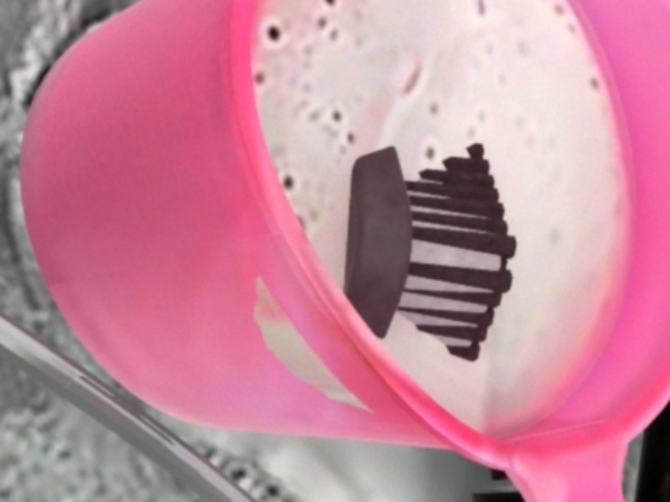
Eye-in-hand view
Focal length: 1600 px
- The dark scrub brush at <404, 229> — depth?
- Approximately 340 millimetres.
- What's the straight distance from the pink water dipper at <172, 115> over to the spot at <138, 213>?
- Straight line: 28 millimetres.
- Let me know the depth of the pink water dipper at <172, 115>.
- It's 337 millimetres away.
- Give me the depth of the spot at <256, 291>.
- It's about 336 millimetres away.
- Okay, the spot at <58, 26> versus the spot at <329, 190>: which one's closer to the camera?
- Should be the spot at <329, 190>.
